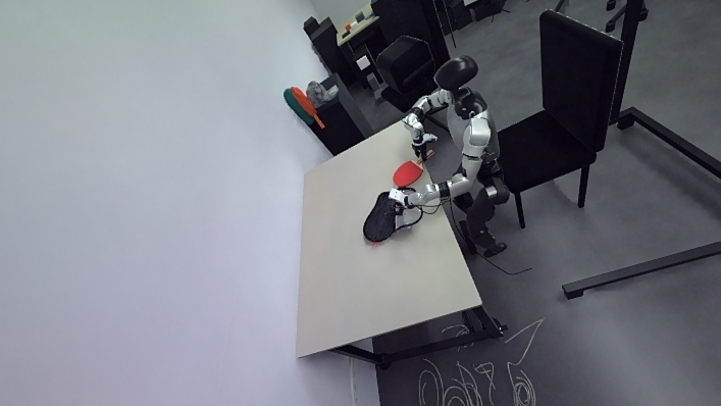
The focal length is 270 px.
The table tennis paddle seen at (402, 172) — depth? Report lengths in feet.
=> about 4.6 feet
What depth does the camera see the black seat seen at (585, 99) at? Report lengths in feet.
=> about 3.7 feet
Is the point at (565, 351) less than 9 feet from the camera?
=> yes
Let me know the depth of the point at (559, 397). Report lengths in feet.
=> about 4.0 feet
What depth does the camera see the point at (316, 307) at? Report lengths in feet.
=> about 4.0 feet
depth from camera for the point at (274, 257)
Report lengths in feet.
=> about 4.2 feet
